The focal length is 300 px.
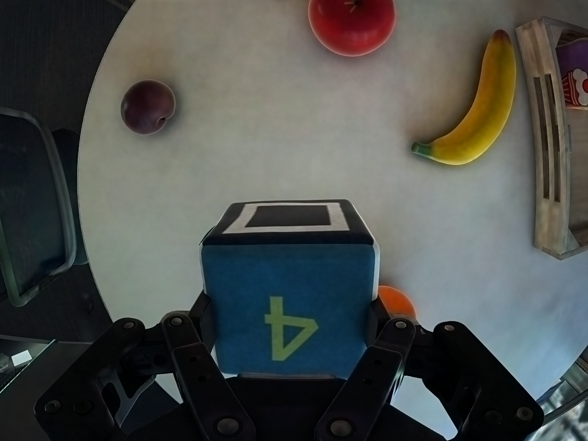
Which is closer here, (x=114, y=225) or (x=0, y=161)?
(x=114, y=225)

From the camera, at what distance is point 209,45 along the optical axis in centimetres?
26.1

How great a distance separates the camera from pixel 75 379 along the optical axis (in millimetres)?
64

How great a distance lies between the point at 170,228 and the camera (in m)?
0.305

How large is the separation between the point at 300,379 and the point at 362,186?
0.237 m

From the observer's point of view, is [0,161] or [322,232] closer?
[322,232]

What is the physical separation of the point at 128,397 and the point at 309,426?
71 millimetres

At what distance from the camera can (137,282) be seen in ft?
1.055

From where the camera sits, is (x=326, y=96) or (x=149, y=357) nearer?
(x=149, y=357)

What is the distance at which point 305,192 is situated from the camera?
0.296 meters

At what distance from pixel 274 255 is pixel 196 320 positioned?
4.2cm

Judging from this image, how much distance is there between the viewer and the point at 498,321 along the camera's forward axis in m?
0.334

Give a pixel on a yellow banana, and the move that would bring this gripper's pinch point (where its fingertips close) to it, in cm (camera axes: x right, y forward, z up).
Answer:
[497, 74], offset (20.5, 7.1, 18.6)

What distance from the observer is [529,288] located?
322 mm

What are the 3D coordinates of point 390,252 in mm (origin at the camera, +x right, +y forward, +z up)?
(103, 310, -34)

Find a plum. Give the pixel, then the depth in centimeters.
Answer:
(139, 115), 22.9 centimeters

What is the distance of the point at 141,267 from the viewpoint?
0.317 m

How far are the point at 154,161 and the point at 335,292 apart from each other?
249 mm

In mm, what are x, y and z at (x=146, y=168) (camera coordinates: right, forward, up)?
(-156, 290, 55)
